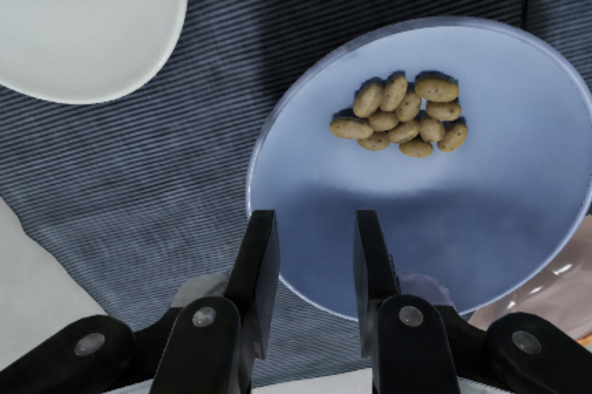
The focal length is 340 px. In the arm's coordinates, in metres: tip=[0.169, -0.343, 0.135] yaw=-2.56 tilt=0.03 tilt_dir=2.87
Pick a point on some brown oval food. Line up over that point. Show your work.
Brown oval food: at (368, 105)
Going straight down, the gripper lands at: (316, 129)
Error right in the picture ≈ 0.027 m
Error up in the picture ≈ 0.014 m
Picture right, in the arm's axes = (cos(yaw), sin(yaw)) = (cos(-2.56), sin(-2.56)) = (-0.836, -0.549)
Picture up, in the arm's axes = (-sin(yaw), cos(yaw)) = (0.549, -0.836)
Move = error right × picture right + error up × picture up = 0.027 × (-0.836, -0.549) + 0.014 × (0.549, -0.836) = (-0.015, -0.027) m
New position = tip + move = (0.169, -0.343) + (-0.015, -0.027) = (0.154, -0.370) m
Distance to move = √((-0.015)² + (-0.027)²) = 0.031 m
Already lined up (within 0.02 m)? 0.031 ≥ 0.02, so no
